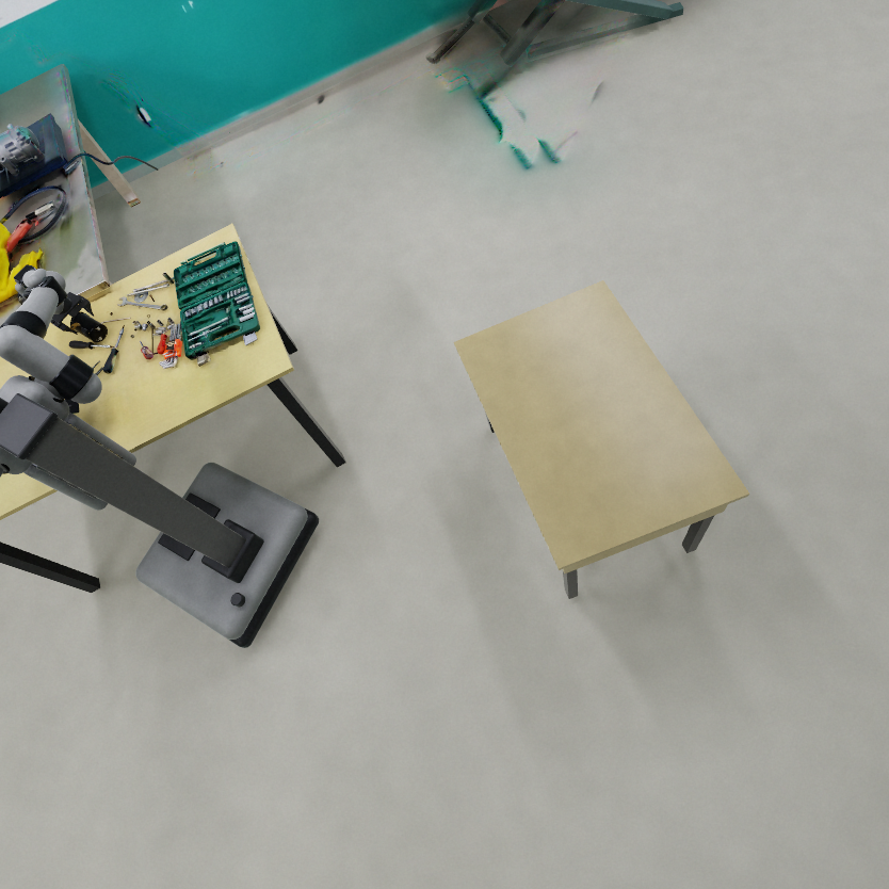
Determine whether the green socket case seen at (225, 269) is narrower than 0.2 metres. No.
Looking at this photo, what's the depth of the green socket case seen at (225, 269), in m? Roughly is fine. Maybe 2.1 metres.
